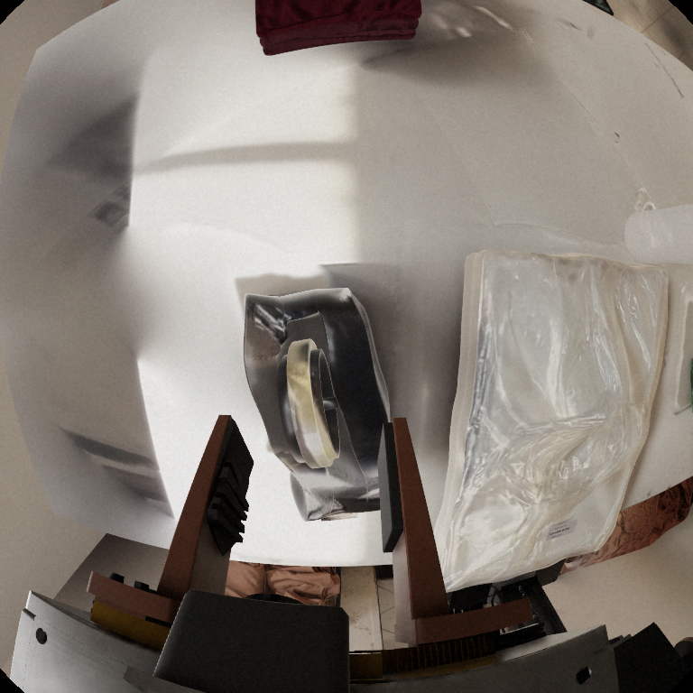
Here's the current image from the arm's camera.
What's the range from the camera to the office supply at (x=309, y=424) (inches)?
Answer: 6.8in
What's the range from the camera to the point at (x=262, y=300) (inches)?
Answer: 8.0in
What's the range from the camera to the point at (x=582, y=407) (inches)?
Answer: 9.2in
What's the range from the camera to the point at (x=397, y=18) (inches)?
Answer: 7.2in
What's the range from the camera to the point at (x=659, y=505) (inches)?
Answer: 35.1in
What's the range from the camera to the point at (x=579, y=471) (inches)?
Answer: 10.2in
